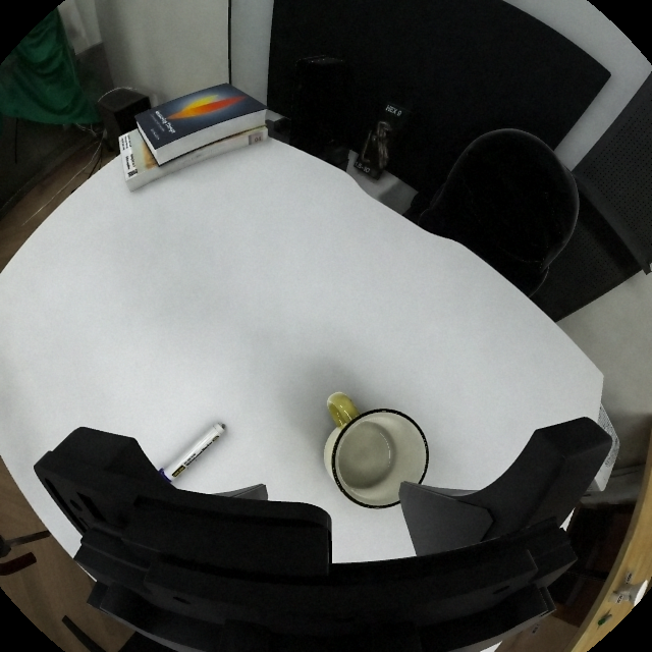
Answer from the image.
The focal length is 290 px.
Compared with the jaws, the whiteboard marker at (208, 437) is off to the left.
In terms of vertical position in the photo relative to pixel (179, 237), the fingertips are further down.
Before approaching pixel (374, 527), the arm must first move 2in to the right and 8in down.
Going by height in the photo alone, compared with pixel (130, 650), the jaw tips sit higher.
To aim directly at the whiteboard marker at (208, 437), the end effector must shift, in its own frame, down.
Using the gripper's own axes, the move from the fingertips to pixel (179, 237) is 9in to the left, 5in up and 12in forward.
